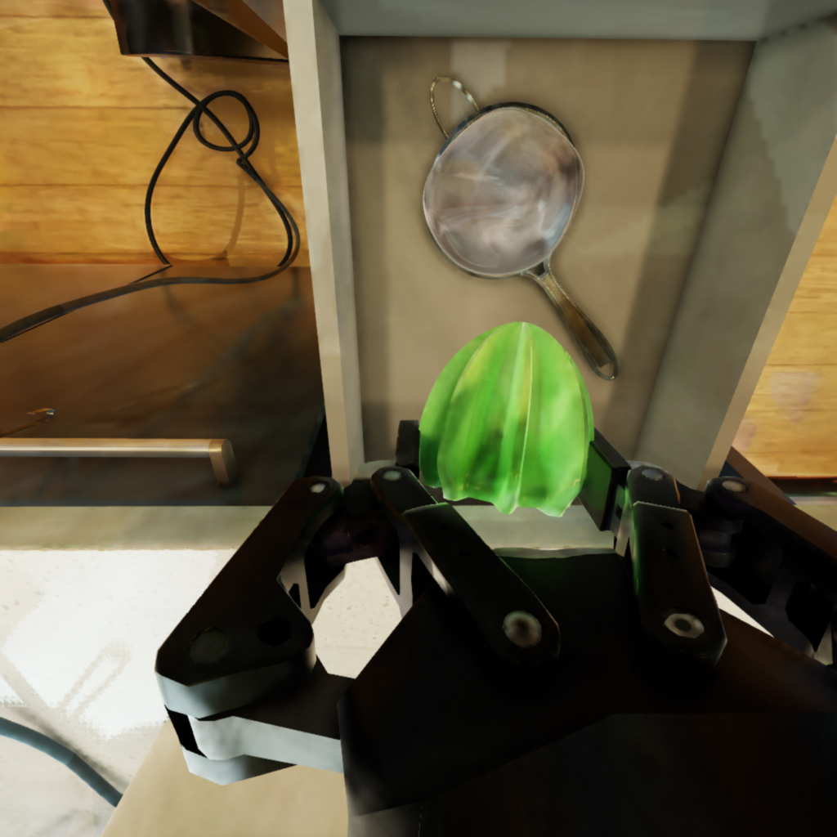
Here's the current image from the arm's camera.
fingertip-to-small mesh strainer displacement:
0.9 inches to the right, 2.9 inches up and 5.2 inches forward.
required lateral move for the power cord at (18, 327):
Left.
TCP approach offset of the power cord at (18, 327):
8.3 inches.
